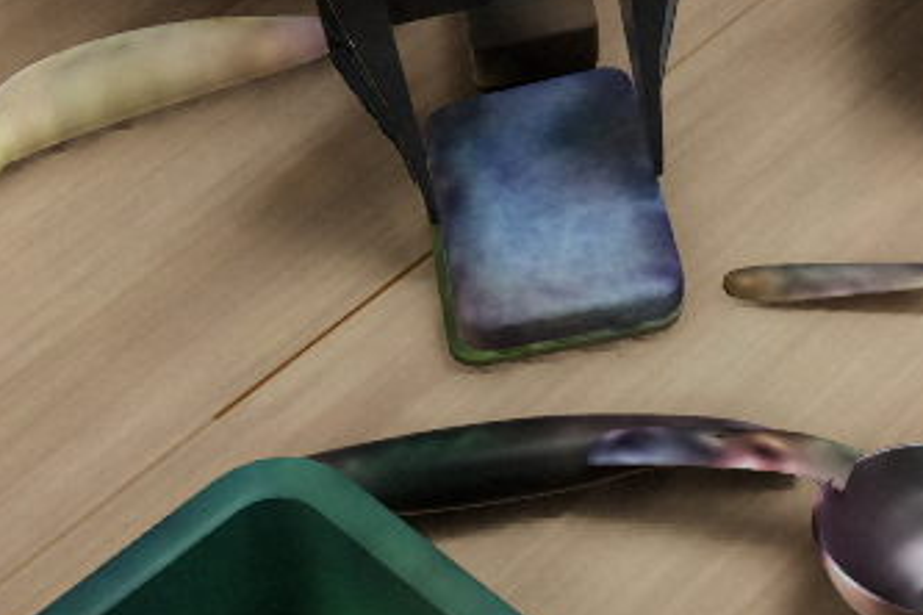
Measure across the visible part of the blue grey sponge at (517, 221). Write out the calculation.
True size ≈ 8.1 cm
Edges: (429, 239), (662, 193)
Size in the image = sqrt((662 - 429)^2 + (239 - 193)^2) = 237 px
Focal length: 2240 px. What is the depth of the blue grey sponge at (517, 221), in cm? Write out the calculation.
Depth = focal length * true size / size in the image = 2240 * 8.1 / 237 = 76.6 cm
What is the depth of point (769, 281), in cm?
74.1
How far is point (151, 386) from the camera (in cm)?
75.4
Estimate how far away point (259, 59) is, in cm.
84.7
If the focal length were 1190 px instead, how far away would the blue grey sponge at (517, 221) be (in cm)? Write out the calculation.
Depth = focal length * true size / size in the image = 1190 * 8.1 / 237 = 40.7 cm
